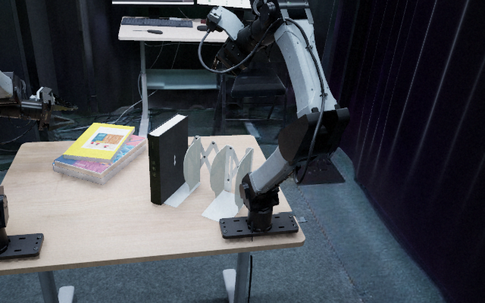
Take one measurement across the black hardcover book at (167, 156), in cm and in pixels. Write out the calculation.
Real size ≈ 22.5 cm
Opposite edges: (167, 119), (167, 199)
Apparent size = 199 - 119 = 80 px
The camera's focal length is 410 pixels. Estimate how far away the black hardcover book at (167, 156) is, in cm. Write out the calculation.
Distance = focal length · real size / apparent size = 410 · 22.5 / 80 = 115.3 cm
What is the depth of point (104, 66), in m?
3.032
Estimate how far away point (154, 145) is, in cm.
103.6
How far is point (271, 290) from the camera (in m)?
1.753
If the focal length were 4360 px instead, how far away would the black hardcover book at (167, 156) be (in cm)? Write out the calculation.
Distance = focal length · real size / apparent size = 4360 · 22.5 / 80 = 1226.2 cm
